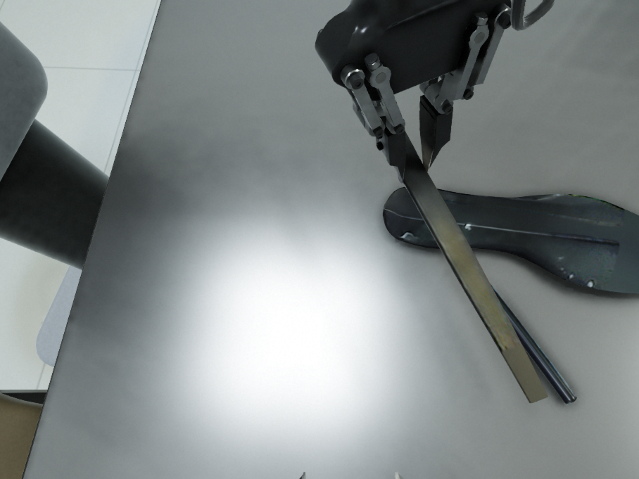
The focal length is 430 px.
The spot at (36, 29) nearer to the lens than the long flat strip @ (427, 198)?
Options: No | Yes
No
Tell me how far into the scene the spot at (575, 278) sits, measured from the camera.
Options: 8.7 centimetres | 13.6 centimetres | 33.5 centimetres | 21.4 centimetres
33.5 centimetres
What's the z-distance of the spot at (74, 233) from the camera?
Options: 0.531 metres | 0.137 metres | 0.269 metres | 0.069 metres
0.531 metres
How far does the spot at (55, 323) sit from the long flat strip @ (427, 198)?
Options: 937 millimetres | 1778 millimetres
937 millimetres
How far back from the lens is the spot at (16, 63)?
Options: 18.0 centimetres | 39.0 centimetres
39.0 centimetres
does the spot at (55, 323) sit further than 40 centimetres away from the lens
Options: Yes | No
Yes
